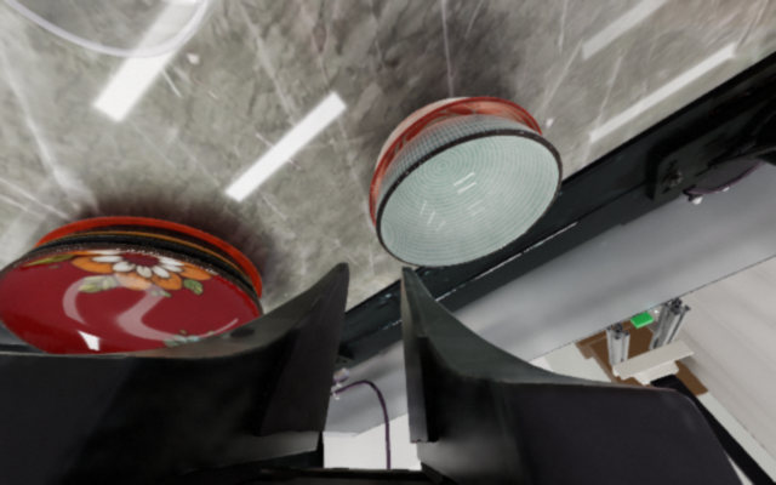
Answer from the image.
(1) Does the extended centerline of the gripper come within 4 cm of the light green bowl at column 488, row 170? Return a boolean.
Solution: false
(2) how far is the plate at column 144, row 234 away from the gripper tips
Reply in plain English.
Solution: Approximately 15.4 cm.
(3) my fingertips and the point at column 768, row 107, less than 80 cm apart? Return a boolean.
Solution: true
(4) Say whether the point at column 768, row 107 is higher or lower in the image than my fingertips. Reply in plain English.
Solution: The point at column 768, row 107 is higher in the image.
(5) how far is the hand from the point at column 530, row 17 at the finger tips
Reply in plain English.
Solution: 17.6 cm in a straight line.
